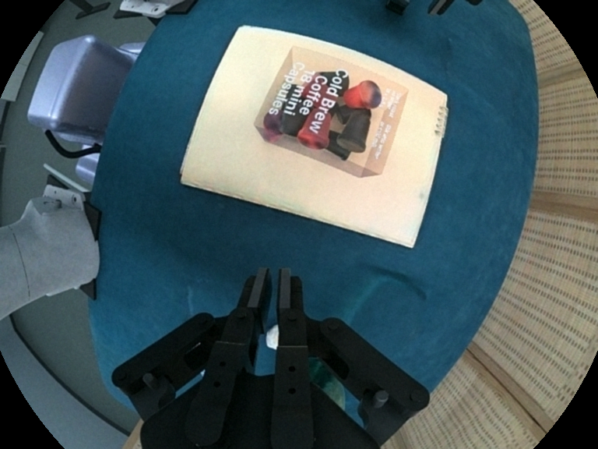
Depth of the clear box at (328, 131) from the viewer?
6.6 in
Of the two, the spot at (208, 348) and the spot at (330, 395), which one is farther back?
the spot at (330, 395)
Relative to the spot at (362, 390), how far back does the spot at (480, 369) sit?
12.9 in
